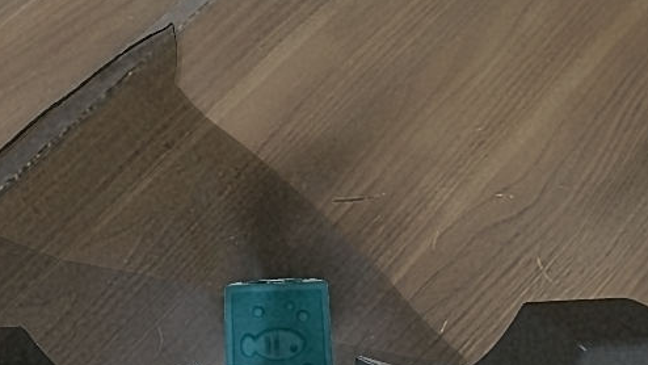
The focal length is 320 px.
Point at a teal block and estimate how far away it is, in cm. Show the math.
Pixel: (295, 314)
Edge pixels: (225, 339), (330, 333)
Apparent size = √((330 - 225)² + (339 - 333)²) = 105 px
Real size ≈ 5.3 cm
Depth = focal length · real size / apparent size = 320 · 5.3 / 105 = 16.2 cm
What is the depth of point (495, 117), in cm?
24.1
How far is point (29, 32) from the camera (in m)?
0.245
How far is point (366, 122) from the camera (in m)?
0.239
